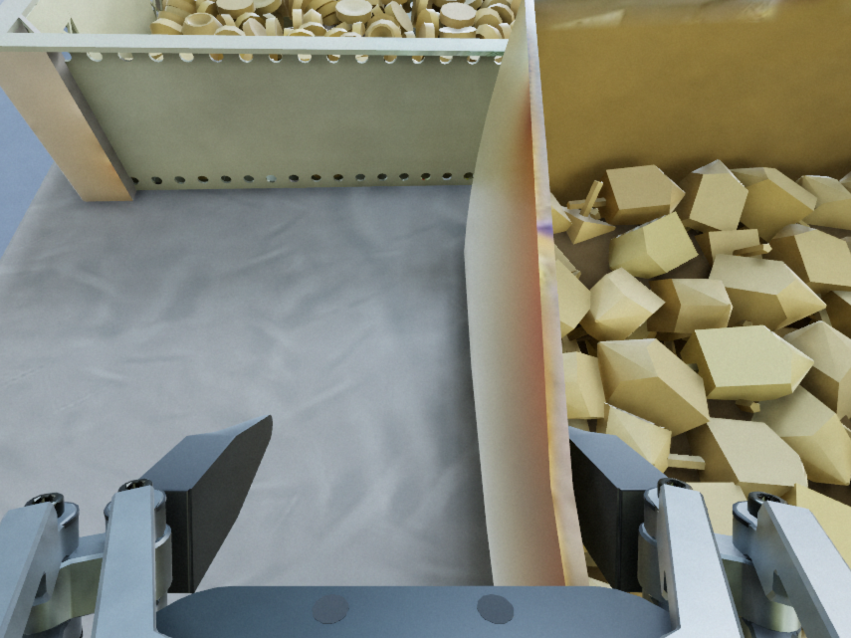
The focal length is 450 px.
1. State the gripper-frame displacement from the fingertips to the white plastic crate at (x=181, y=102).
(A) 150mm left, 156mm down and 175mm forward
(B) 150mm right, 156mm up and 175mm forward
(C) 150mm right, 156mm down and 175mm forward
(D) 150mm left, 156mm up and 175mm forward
D
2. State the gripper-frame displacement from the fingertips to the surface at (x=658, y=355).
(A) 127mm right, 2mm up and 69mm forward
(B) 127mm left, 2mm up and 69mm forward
A
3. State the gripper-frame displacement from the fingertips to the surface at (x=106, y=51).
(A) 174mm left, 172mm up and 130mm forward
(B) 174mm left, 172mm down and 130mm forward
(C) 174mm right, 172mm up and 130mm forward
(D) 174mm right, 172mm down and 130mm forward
A
